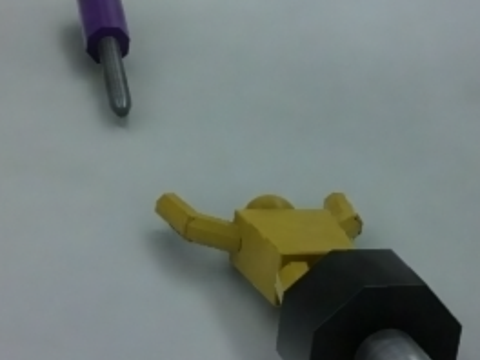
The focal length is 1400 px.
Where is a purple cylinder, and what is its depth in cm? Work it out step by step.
Pixel: (91, 2)
Edges: (85, 49), (130, 38)
Span in pixels = √((130 - 85)² + (49 - 38)²) = 46 px
Real span ≈ 1.1 cm
Distance = focal length · real span / span in pixels = 1400 · 1.1 / 46 = 33.5 cm
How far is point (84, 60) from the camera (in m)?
0.327
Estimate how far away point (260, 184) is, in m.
0.284
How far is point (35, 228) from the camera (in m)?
0.258
